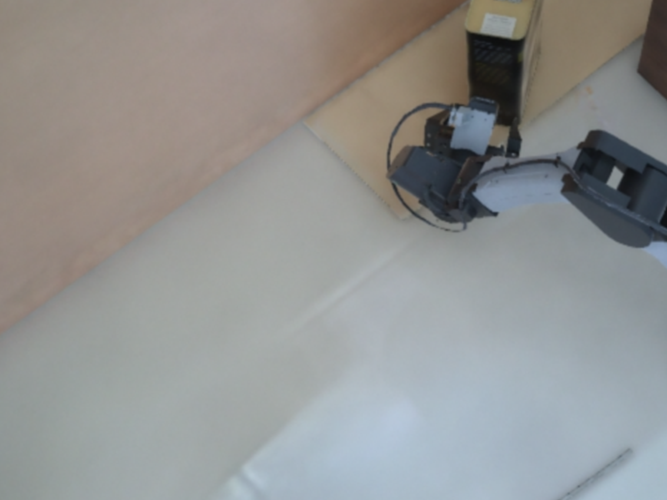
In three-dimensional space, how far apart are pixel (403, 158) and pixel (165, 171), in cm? 38 cm
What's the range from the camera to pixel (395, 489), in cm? 150 cm
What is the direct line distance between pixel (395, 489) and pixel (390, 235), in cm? 39 cm
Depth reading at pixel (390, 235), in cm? 166 cm
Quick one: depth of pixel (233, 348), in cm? 162 cm
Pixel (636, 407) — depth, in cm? 150 cm
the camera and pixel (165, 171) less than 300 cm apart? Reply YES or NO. YES
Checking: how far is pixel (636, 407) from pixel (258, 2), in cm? 78 cm
